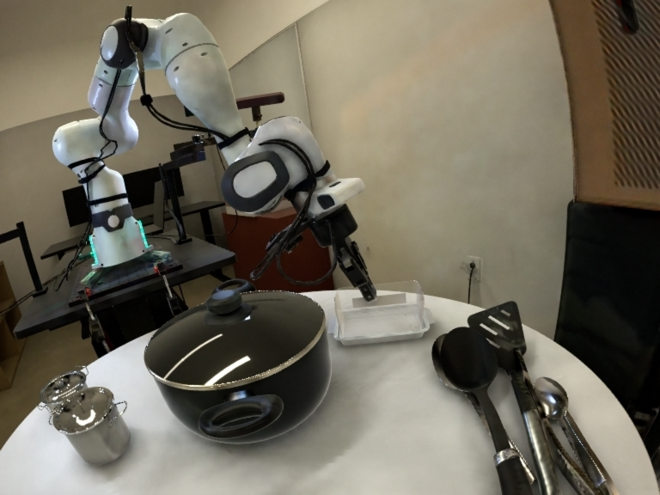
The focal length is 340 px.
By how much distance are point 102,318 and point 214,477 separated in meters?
1.32

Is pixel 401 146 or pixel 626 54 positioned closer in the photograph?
pixel 626 54

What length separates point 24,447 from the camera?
30.0 centimetres

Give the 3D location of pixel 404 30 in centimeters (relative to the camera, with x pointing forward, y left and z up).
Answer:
(132.7, -34.8, 101.6)

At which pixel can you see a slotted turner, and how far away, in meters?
(506,357), 0.406 meters

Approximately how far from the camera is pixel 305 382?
0.35 metres

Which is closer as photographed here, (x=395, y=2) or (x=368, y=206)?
(x=395, y=2)

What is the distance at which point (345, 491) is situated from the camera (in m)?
0.28

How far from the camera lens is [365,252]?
1996 mm

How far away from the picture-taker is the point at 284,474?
30.4 centimetres

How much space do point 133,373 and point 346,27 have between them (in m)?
1.83

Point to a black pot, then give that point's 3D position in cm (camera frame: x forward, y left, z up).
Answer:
(265, 406), at (27.0, 5.6, -14.0)

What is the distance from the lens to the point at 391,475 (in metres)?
0.29

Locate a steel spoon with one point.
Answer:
(546, 385)

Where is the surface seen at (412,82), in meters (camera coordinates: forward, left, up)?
(1.402, -0.384, 0.762)

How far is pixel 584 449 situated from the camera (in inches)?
8.57

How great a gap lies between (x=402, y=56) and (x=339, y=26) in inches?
19.39

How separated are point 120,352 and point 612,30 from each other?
1044 millimetres

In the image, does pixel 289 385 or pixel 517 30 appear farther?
pixel 517 30

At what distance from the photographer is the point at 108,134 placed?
27.21 inches
